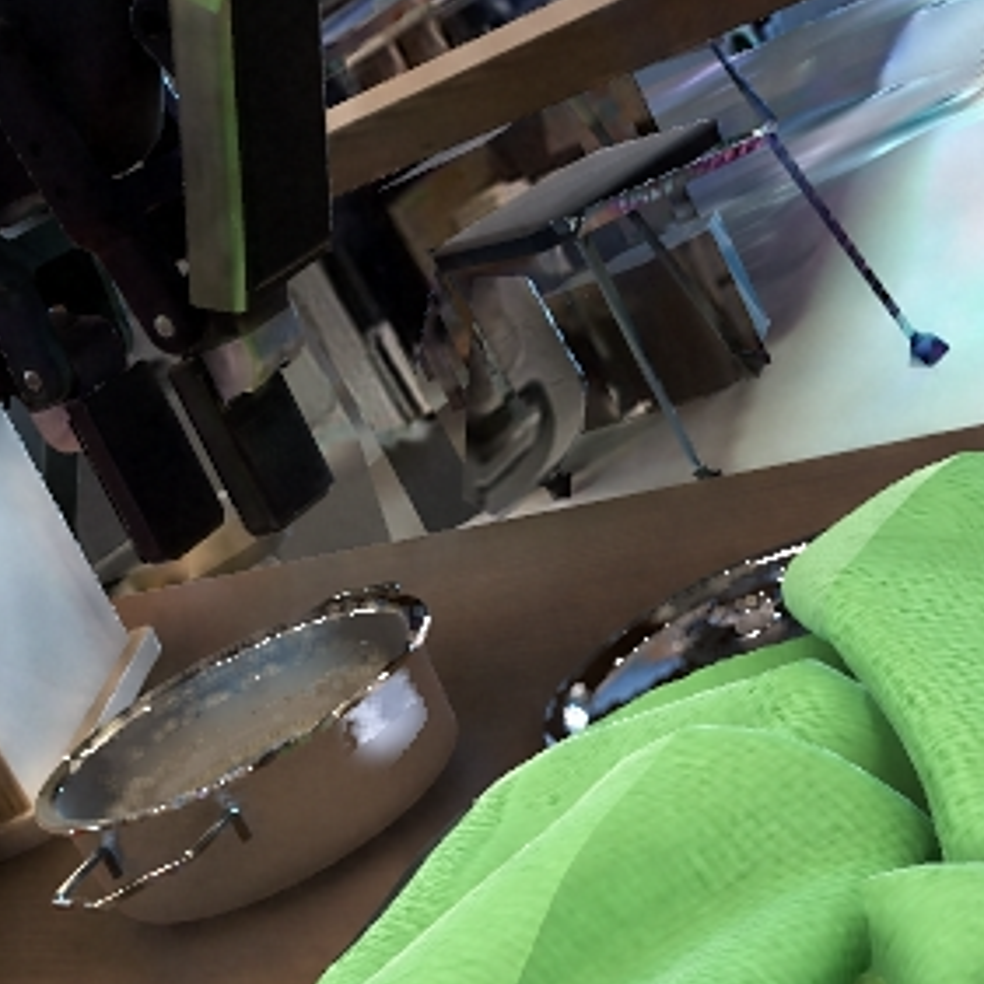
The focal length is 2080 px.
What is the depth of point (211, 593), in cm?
72.0
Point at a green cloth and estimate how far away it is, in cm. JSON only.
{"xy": [954, 933], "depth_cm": 22.5}
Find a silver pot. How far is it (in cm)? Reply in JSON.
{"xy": [369, 733], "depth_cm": 43.3}
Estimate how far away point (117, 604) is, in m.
0.780
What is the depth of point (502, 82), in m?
0.470
